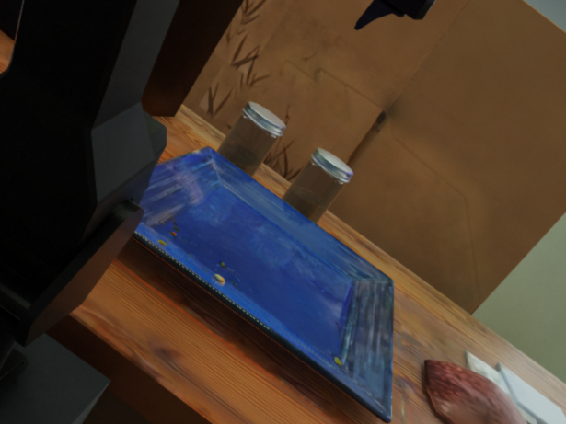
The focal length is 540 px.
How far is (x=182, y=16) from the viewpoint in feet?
2.226

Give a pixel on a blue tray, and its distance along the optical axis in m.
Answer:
(308, 298), 0.563 m

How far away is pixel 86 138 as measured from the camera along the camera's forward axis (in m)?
0.204

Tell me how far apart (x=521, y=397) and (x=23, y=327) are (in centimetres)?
65.6

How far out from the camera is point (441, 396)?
0.548 metres

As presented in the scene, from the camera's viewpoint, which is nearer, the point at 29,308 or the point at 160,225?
the point at 29,308

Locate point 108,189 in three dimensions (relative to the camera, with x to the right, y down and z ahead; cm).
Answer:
(-7.1, -0.9, 22.0)

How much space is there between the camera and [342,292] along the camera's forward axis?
631mm

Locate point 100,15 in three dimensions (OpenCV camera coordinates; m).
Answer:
(-0.059, -0.064, 0.177)

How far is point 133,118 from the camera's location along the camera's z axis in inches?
8.95

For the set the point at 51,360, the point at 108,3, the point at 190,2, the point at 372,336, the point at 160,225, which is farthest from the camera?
the point at 190,2

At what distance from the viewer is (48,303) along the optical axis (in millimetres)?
216

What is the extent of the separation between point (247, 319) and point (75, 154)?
0.827 ft

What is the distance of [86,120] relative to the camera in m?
0.200

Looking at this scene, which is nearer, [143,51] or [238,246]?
[143,51]

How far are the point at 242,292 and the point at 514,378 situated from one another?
0.461 m

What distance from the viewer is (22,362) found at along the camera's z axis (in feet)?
0.957

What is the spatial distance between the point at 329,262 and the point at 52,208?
0.489m
